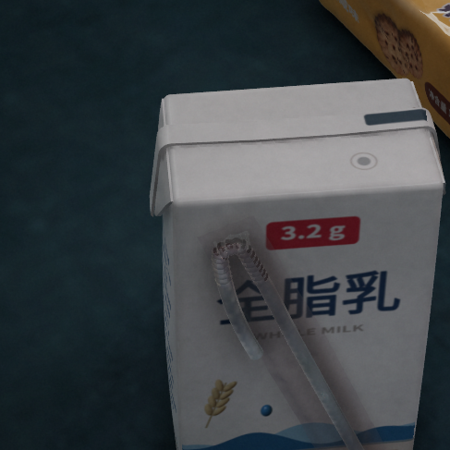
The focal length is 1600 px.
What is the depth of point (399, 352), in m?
0.407
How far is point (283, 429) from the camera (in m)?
0.419
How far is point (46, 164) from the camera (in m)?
0.531
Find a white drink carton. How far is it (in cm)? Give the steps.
Location: (307, 180)
Opposite edges: (162, 264), (435, 264)
Apparent size = 435 - 162 = 273 px
Real size ~ 6.5 cm
Depth = focal length * real size / apparent size = 1600 * 6.5 / 273 = 38.1 cm
